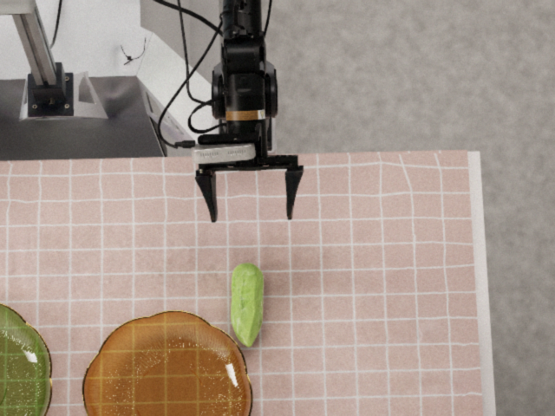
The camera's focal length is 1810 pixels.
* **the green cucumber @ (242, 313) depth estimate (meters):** 2.68
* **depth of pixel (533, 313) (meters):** 3.49
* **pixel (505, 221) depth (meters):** 3.54
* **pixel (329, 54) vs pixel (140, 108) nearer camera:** pixel (140, 108)
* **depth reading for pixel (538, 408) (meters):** 3.44
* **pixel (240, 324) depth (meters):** 2.68
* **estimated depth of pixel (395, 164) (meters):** 2.79
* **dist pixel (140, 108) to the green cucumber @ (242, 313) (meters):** 0.49
